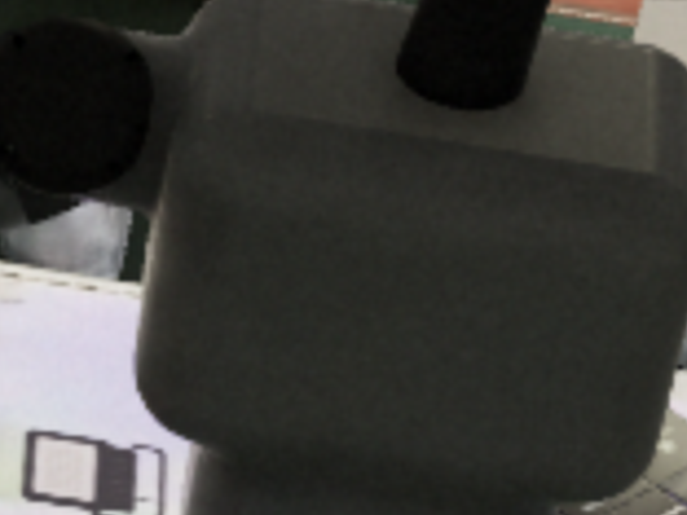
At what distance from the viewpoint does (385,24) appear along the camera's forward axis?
3674 millimetres

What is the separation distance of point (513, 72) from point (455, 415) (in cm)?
19.9

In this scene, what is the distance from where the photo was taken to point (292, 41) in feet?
11.954

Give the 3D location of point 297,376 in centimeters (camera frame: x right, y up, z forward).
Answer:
(-2.6, -6.7, 364.2)

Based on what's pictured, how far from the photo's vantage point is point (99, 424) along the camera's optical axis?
4.278 meters

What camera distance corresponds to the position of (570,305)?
11.825 ft

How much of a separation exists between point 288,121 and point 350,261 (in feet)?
0.282

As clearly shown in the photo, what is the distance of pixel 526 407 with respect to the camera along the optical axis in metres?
3.647

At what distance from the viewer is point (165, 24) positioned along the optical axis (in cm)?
471.2

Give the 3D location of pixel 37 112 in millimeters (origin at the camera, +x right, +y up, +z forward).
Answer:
(-171, 81, 3617)

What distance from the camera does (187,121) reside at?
3603 millimetres

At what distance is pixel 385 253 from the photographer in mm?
3589

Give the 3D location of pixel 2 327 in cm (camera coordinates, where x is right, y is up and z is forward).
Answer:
(-22.9, -4.7, 434.7)

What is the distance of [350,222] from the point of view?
3579mm
